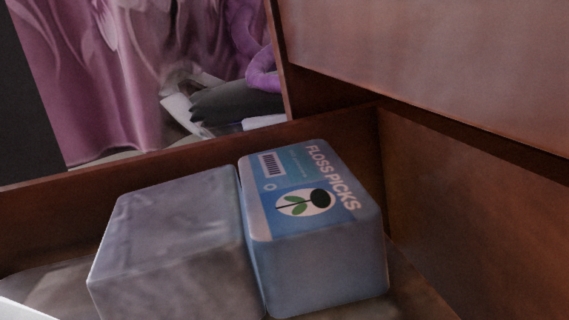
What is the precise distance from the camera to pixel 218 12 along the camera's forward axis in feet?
3.036

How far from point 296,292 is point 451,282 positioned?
86 millimetres

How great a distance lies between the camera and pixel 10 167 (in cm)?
39.6

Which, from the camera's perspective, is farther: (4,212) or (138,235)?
(4,212)

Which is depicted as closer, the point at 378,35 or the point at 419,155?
the point at 378,35

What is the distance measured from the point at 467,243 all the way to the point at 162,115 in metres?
0.760

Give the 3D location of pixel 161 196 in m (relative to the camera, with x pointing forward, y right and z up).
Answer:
(0.190, -0.056, -0.017)

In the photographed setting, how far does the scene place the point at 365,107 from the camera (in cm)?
24.0

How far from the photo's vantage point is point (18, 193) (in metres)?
0.218

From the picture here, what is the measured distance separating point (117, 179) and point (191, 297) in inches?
4.11

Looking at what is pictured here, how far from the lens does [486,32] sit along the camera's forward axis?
0.063 m

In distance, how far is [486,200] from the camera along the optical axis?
0.148 metres

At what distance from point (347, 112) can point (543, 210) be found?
13.0 cm

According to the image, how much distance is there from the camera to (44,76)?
30.71 inches

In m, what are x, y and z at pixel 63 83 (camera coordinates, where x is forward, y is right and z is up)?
(0.803, -0.428, 0.148)

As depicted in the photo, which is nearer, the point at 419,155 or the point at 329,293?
the point at 329,293

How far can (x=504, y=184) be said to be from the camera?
5.34 inches
